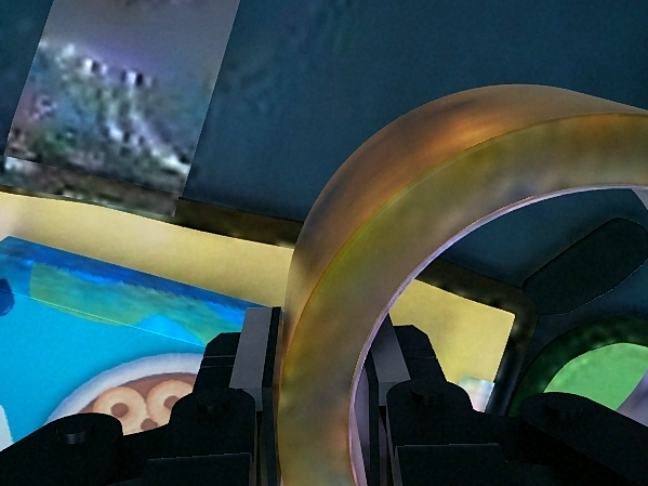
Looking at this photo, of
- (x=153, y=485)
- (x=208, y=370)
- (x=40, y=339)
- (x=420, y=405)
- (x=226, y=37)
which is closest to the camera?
(x=153, y=485)

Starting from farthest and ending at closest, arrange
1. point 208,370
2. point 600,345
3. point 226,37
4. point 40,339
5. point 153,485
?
point 600,345
point 226,37
point 40,339
point 208,370
point 153,485

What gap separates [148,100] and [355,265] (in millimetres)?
139

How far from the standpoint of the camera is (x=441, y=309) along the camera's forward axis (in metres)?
0.256

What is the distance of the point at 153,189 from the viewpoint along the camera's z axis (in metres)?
0.242

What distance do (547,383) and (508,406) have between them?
0.050 ft

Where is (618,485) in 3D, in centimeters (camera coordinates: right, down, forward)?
(3.5, 2.9, 9.5)

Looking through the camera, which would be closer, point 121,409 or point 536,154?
point 536,154

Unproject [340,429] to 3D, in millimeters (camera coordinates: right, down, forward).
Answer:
(3, 30, 127)

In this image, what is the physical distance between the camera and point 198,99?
238 millimetres

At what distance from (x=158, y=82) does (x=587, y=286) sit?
150 millimetres

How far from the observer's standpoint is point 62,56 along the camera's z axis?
234mm

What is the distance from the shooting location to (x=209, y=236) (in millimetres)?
247

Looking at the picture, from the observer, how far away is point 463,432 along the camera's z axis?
10.5cm

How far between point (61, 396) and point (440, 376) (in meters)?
0.124

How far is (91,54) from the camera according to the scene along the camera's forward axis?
23.4cm

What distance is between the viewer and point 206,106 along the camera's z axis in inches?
9.42

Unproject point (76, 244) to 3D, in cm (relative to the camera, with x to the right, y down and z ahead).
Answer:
(-7.7, 0.0, 24.6)

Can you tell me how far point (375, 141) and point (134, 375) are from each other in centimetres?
9.9

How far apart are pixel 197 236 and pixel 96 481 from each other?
14.7cm

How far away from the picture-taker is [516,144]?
116 mm

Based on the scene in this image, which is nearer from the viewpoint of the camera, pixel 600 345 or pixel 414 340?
pixel 414 340

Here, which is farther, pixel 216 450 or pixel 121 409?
pixel 121 409
